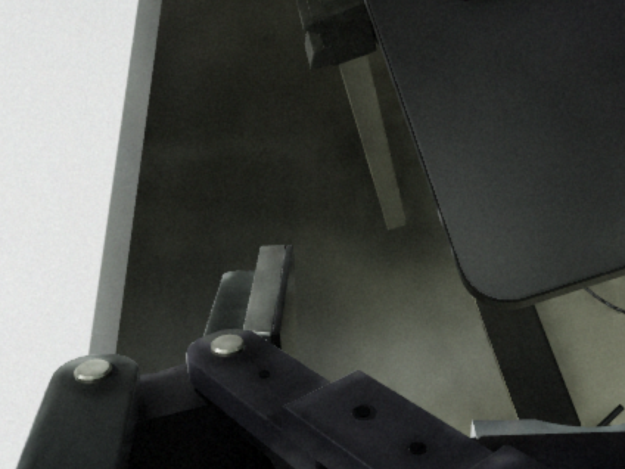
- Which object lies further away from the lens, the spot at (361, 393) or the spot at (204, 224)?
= spot at (204, 224)
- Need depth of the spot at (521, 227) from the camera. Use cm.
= 31.1
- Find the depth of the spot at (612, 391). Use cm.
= 98.9
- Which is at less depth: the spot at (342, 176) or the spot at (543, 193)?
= spot at (543, 193)
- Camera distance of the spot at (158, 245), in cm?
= 121.1
